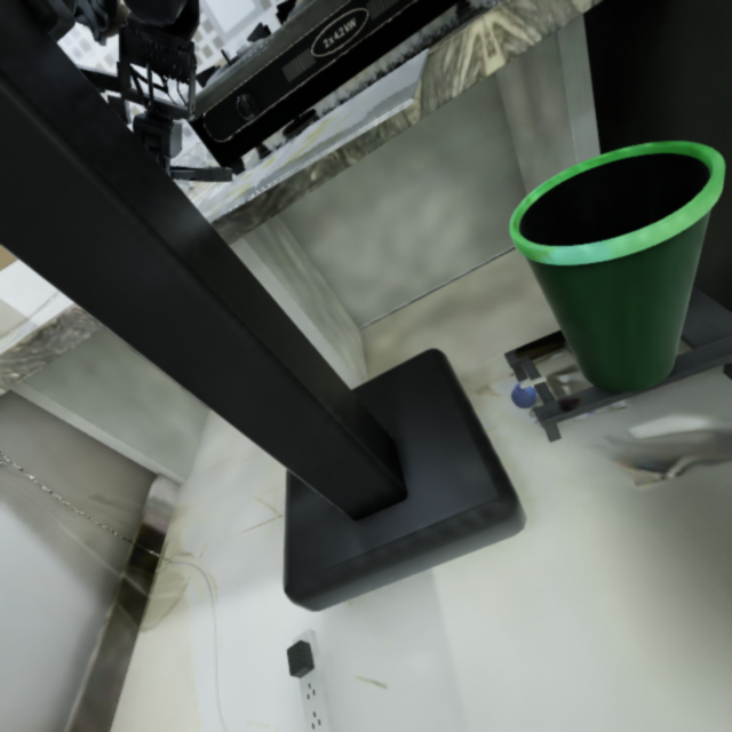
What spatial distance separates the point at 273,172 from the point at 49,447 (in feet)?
4.369

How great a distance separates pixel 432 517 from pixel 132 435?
1348 mm

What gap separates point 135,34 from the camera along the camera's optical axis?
0.533 metres

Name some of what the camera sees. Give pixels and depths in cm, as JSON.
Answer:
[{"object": "green round bin", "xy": [643, 240], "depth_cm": 55.2}]

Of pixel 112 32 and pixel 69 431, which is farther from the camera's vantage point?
pixel 69 431

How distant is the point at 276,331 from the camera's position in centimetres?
61.8

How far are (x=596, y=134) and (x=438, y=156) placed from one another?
22.07 inches

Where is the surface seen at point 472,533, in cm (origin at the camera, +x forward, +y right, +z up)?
(75.9, 21.5, -33.7)

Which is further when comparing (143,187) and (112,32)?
(112,32)

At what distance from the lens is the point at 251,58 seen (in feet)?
2.451

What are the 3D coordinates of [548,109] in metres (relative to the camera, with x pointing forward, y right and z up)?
(1.012, 0.490, 0.690)

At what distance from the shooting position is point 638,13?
2.662 feet

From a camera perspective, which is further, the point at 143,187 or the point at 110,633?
the point at 110,633

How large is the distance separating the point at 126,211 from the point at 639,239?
0.679m

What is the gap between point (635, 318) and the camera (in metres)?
0.680

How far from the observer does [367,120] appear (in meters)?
0.500

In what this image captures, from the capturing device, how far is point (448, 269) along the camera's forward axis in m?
1.679

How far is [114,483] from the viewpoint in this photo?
1470mm
